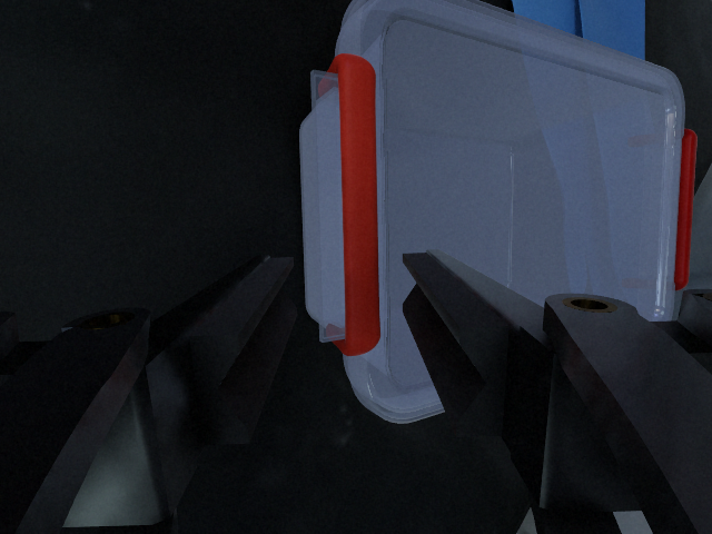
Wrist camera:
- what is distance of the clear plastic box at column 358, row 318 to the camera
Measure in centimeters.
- approx. 10.9 centimeters
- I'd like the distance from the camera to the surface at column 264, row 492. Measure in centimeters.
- approx. 20.5 centimeters
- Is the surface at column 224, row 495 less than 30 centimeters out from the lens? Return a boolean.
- true
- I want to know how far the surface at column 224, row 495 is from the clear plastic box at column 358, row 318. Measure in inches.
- approx. 6.0 inches
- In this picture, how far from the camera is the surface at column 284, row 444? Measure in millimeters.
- approx. 209 millimeters
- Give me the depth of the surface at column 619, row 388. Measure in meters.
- approx. 0.029 meters
